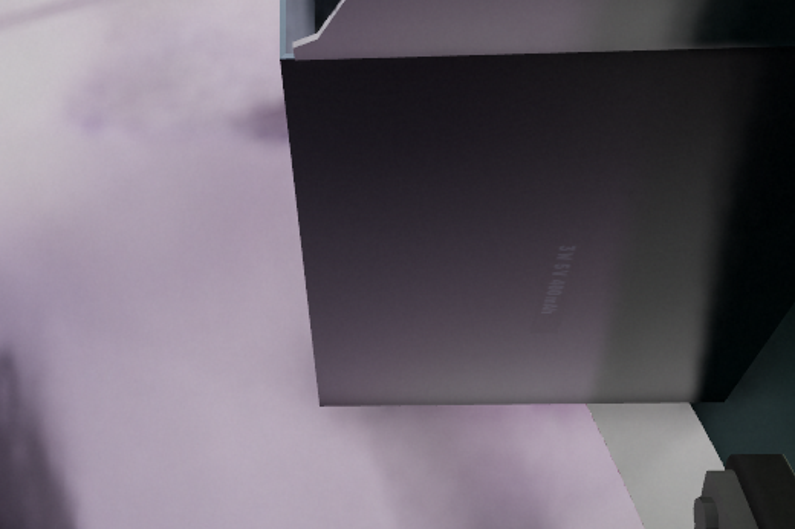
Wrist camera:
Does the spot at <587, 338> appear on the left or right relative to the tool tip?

right

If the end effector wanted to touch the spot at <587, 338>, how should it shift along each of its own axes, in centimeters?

The gripper should go 4.8 centimeters right, 4.0 centimeters down and 6.6 centimeters forward.

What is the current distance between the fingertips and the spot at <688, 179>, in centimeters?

It measures 6.3 centimeters.

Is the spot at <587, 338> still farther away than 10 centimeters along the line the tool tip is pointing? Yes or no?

No

